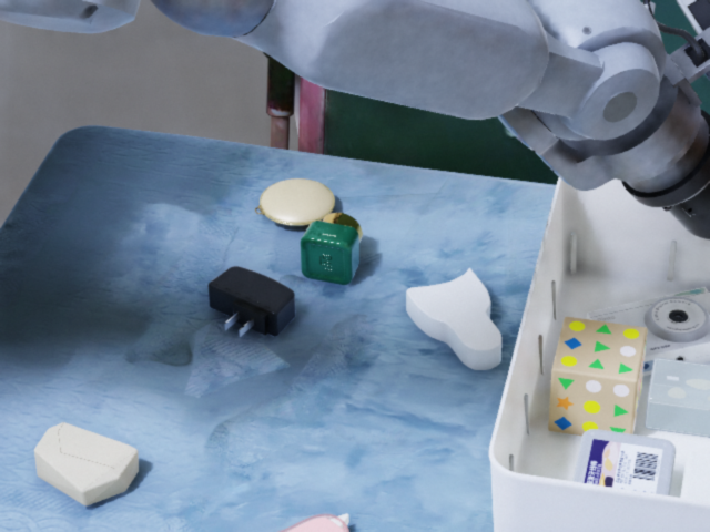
[INFO] the black block at (246, 303) depth value (meters): 1.5
[INFO] farther item, the patterned cube at (595, 360) vs the round case at (312, 200): round case
[INFO] measured depth of pixel (464, 395) (meters): 1.4
[INFO] the green bottle at (324, 256) depth value (meters): 1.5
[INFO] pixel (397, 300) distance from viewpoint (meters): 1.5
[INFO] pixel (254, 529) camera range (meters): 1.3
